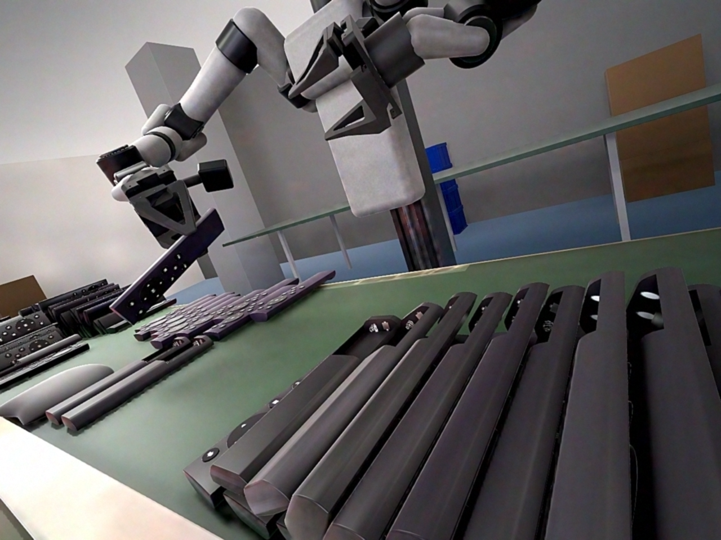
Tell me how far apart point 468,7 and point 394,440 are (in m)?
0.394

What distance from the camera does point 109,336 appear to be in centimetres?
82.4

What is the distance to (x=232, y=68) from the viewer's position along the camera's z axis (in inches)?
30.06

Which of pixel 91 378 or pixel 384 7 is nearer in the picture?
pixel 91 378

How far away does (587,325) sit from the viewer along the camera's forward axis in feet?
0.659

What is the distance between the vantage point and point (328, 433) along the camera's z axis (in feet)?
0.536

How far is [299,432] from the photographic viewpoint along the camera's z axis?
0.174 m

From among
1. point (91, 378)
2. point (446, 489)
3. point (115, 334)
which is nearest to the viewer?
point (446, 489)

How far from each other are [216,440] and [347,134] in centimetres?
35.4

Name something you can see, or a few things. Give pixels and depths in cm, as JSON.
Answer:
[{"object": "dark purple remote housing", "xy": [143, 297], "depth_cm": 41.0}]

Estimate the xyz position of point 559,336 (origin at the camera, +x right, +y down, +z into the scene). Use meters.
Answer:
(0.090, 0.030, 0.159)

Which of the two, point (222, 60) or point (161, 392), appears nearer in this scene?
point (161, 392)

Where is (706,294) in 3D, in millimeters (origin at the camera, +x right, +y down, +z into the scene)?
(175, 12, 178)

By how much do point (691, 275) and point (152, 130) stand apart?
86.9 cm

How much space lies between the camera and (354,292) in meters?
0.518

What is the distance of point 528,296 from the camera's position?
20.2 cm

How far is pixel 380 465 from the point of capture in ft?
0.416

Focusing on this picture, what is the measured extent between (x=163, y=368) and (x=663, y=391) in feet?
1.563
